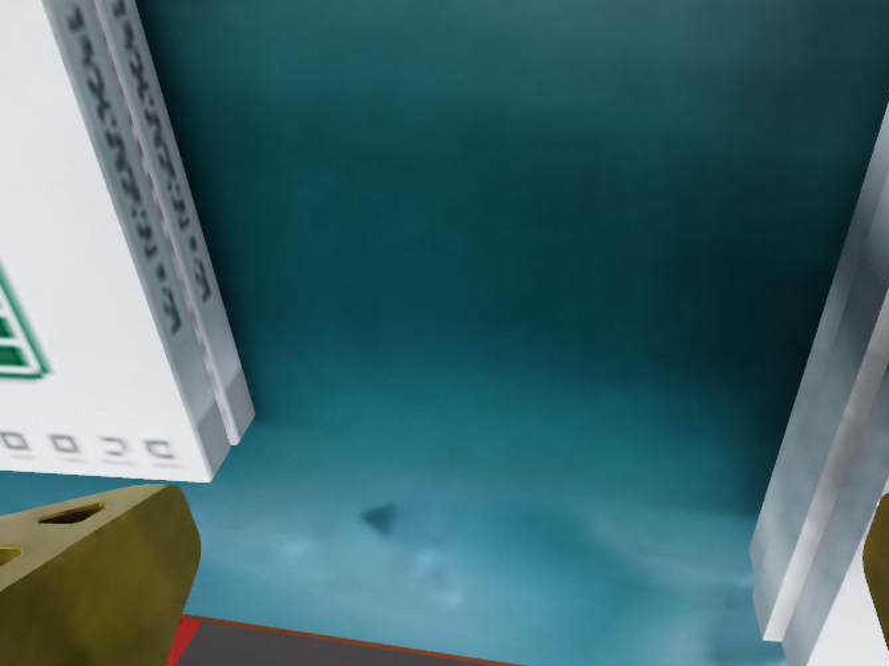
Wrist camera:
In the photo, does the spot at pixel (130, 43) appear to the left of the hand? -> Yes
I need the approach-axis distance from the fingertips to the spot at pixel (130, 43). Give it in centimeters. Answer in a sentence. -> The axial distance from the jaws to the spot at pixel (130, 43) is 7.0 centimeters.
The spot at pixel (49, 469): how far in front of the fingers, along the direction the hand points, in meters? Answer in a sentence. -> Only counting the approach direction, the spot at pixel (49, 469) is forward of the fingertip plane by 0.055 meters.
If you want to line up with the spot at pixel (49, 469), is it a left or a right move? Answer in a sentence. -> To grasp the spot at pixel (49, 469), the jaws have to slide left.
